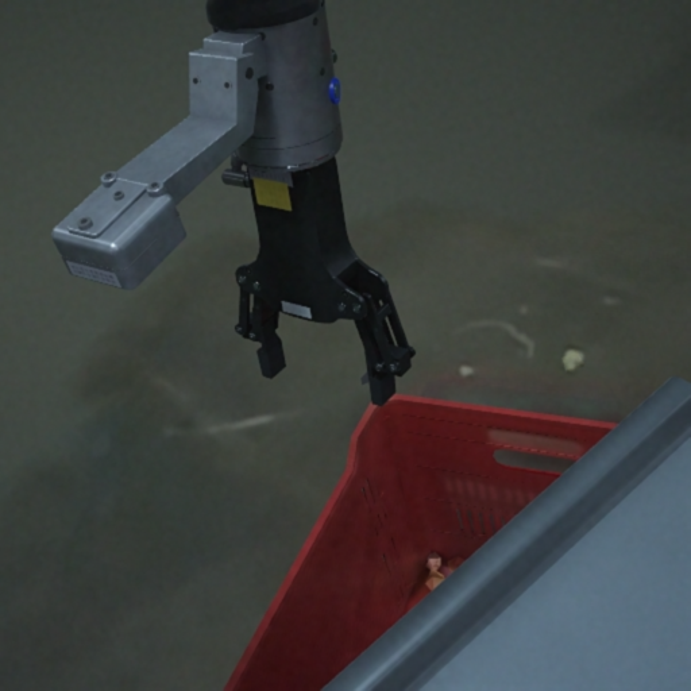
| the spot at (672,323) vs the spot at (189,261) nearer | spot at (672,323) |
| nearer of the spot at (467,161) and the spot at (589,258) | spot at (589,258) |
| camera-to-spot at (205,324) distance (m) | 2.20 |
